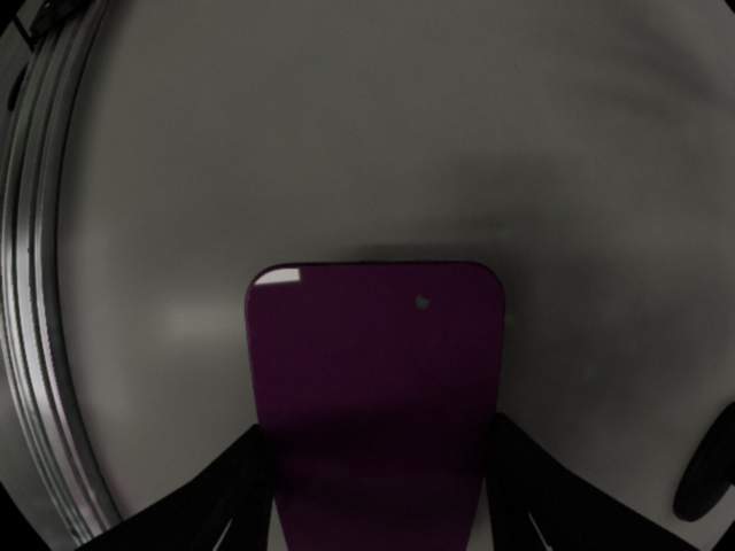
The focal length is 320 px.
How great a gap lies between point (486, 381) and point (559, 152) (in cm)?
11.0

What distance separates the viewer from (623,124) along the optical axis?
12.1 centimetres

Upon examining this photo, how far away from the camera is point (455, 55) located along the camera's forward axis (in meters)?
0.123

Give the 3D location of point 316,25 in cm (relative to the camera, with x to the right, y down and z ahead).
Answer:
(-2.5, -12.3, 12.4)

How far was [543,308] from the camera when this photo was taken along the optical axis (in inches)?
4.92

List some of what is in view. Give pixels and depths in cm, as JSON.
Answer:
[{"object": "phone", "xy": [425, 357], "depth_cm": 8.3}]

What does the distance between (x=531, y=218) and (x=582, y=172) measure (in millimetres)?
40

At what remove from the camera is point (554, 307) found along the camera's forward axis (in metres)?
0.125

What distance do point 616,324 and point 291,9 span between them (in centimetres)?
22.9

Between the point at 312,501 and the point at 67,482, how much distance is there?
0.217 m

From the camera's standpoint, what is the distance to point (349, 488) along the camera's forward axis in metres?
0.087

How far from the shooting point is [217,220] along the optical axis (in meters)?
0.128

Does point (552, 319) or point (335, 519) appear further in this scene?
point (552, 319)

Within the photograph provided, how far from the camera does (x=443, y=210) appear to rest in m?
0.125

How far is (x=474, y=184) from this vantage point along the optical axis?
0.124m

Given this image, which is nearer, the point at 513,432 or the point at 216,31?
the point at 513,432

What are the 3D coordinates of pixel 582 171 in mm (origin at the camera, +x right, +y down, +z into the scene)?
(101, -49, 123)

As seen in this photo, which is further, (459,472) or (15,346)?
(15,346)
